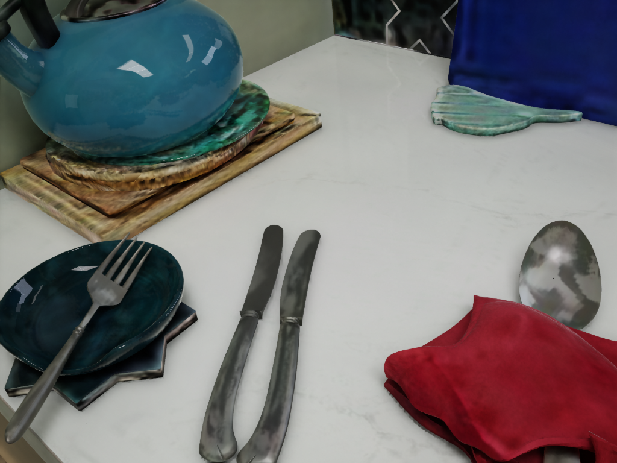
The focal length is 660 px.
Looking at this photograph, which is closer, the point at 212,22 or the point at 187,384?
the point at 187,384

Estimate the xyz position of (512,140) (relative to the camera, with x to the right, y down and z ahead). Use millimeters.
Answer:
(203, -91, 655)

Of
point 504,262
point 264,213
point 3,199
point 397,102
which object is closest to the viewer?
point 504,262

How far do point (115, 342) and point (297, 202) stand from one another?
0.725 ft

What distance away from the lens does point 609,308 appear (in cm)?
44.8

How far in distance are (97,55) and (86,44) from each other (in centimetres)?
1.6

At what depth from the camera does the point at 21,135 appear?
0.668 metres

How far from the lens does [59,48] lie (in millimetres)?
546

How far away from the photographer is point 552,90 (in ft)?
2.264

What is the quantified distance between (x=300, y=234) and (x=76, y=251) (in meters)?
0.176

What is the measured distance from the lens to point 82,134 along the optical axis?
0.554 metres

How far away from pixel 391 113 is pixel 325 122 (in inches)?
2.94

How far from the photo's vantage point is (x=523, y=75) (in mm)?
708

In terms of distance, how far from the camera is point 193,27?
0.565m

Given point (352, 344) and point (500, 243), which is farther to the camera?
point (500, 243)

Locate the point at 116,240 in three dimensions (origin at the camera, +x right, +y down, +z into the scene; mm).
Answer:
(-148, 7, 508)

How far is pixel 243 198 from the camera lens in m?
0.612
